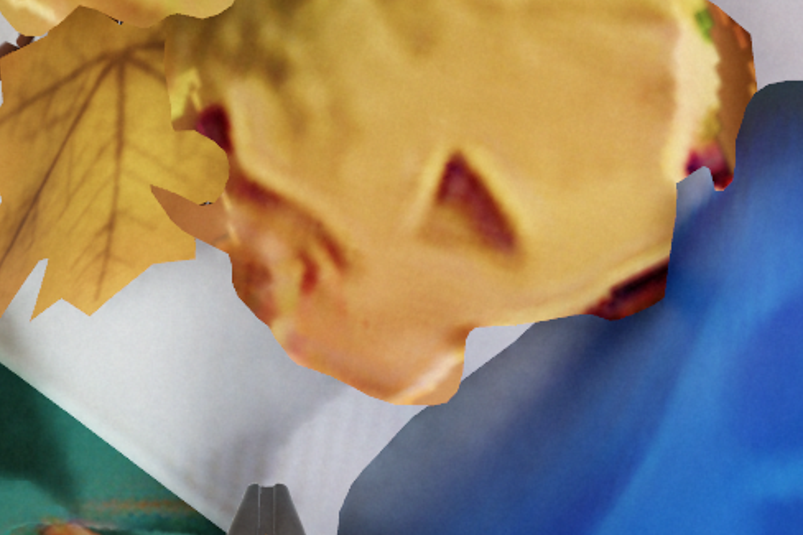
[request] From the tips of the fingers, how far is it to pixel (171, 155) (mm)? Format: JSON
[reply] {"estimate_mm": 55}
[request] Quick one: lateral offset from the jaws to pixel (250, 453) (mm)? Format: JSON Count left as positive.
[reply] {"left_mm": 4}
[request] How far ahead, along the approach direction, is pixel (250, 453) from the gripper fingers (mm)? Format: JSON
[reply] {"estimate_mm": 32}
